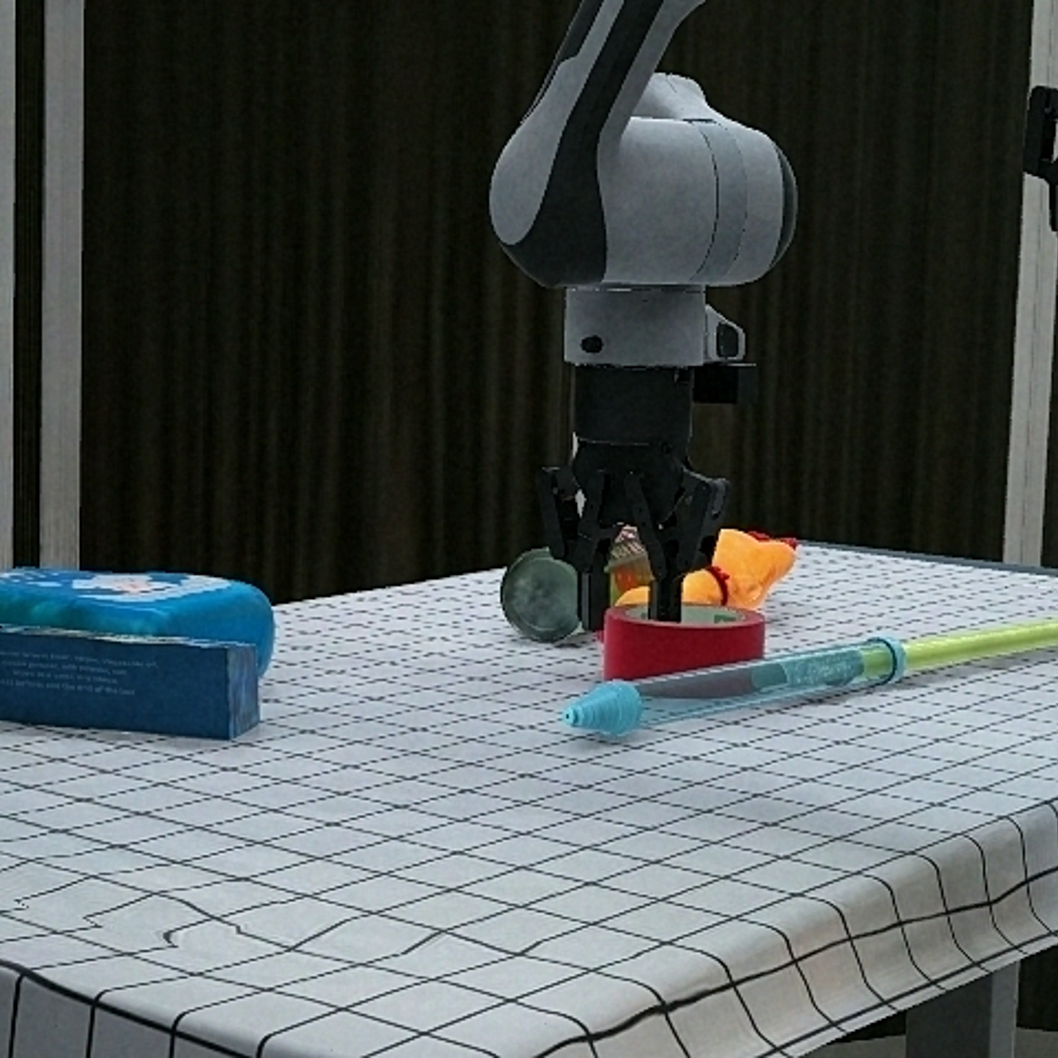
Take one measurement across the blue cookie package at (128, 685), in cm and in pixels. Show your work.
True size ~ 5.4 cm
Endpoints: (125, 733), (132, 637)
Size in the image = sqrt((132 - 125)**2 + (733 - 637)**2) = 96 px
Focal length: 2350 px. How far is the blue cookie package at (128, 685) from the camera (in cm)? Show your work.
Distance = focal length * true size / size in the image = 2350 * 5.4 / 96 = 132.2 cm
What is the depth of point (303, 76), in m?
2.20
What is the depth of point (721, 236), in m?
1.36
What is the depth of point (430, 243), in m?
2.22
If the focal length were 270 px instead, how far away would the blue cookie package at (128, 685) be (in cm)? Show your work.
Distance = focal length * true size / size in the image = 270 * 5.4 / 96 = 15.2 cm
